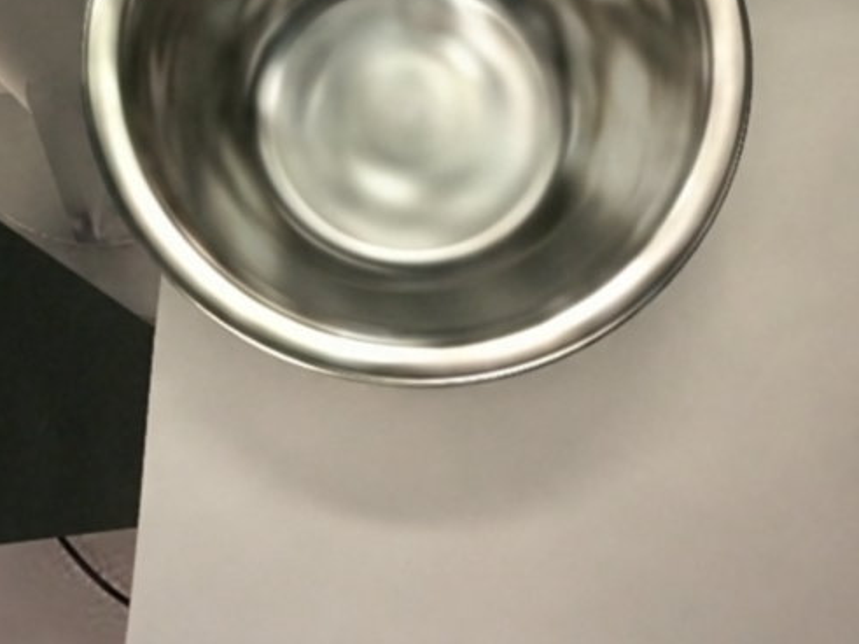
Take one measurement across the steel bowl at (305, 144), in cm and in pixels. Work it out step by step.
Actual size ≈ 13.5 cm
Edge pixels: (79, 70), (751, 70)
Size in the image = 751 - 79 = 672 px
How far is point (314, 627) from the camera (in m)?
0.27
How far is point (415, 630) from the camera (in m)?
0.27
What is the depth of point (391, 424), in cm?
28.2
